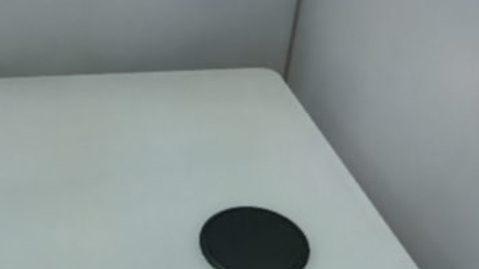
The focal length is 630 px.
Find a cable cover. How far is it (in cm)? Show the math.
Location: (253, 243)
Edge pixels: (199, 245), (308, 245)
Span in pixels = 308 - 199 = 109 px
True span ≈ 5.8 cm
Distance from the camera = focal length × true span / span in pixels = 630 × 5.8 / 109 = 33.5 cm
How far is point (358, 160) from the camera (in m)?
0.472
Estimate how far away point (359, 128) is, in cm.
46.8
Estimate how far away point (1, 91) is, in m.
0.455
